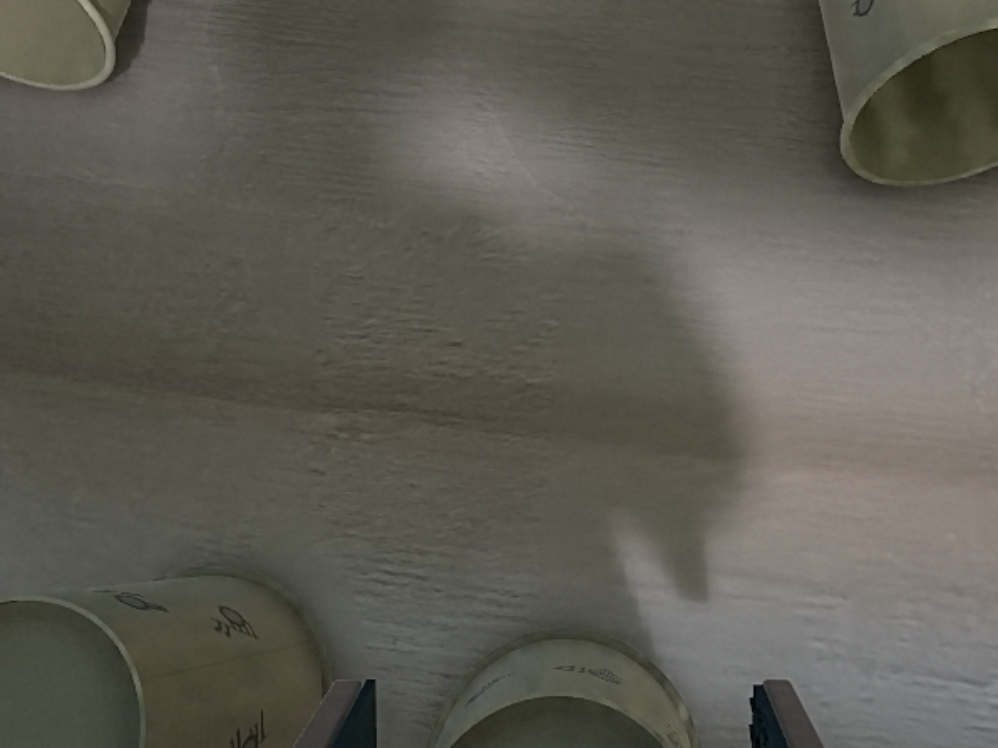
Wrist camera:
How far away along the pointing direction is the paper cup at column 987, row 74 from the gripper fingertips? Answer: 11.1 centimeters
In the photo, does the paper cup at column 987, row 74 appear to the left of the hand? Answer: no
